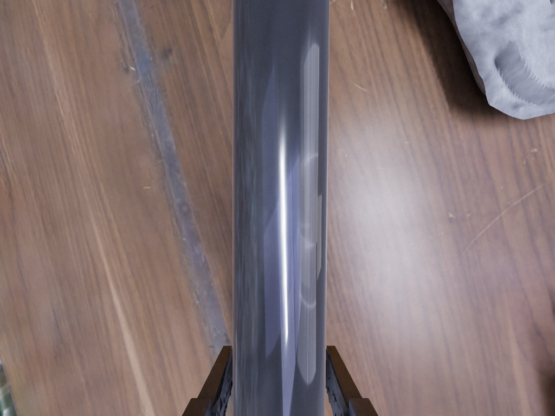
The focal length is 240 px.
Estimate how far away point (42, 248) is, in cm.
26.0
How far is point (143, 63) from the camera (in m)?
0.227
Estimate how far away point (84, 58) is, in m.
0.236
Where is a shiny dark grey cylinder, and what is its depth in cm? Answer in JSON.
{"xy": [282, 303], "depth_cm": 9.3}
